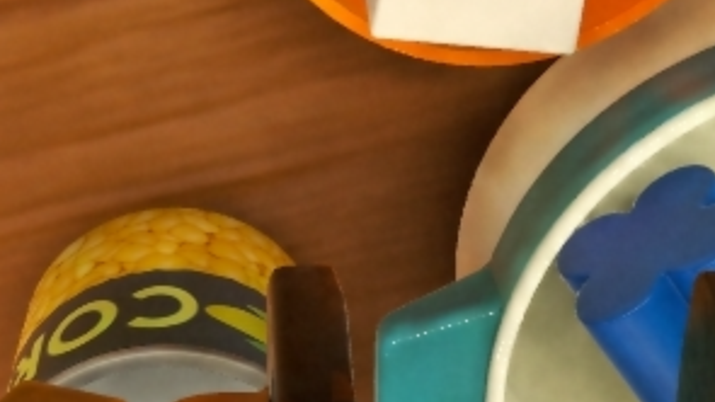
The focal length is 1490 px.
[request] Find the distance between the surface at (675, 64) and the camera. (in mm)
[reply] 252 mm
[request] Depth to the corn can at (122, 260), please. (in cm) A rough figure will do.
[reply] 28 cm
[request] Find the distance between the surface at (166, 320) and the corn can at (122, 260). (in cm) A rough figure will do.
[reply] 3 cm
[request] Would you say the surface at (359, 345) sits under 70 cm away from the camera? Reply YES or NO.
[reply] YES
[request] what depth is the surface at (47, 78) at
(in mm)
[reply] 288 mm
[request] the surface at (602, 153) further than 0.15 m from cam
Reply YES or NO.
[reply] YES
